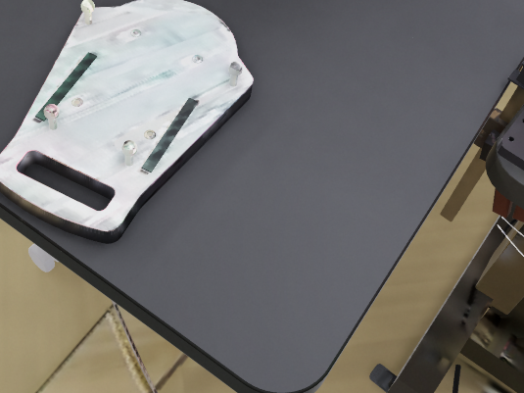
the white plate at x=147, y=106 physical width: 16.0 cm
